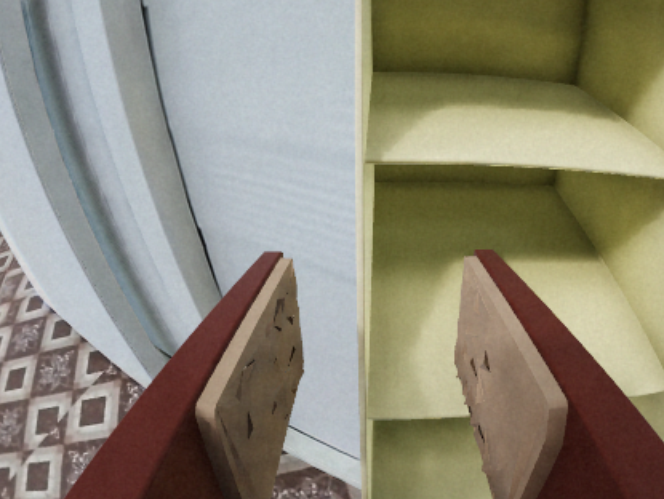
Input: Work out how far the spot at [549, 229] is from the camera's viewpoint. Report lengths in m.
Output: I'd say 0.135m.
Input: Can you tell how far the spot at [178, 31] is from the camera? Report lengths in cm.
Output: It's about 34.3cm away.
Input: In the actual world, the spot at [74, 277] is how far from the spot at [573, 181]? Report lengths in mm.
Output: 889mm
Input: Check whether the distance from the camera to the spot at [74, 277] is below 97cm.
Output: yes
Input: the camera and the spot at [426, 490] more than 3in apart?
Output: yes
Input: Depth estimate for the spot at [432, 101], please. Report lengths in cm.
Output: About 10.8cm from the camera.
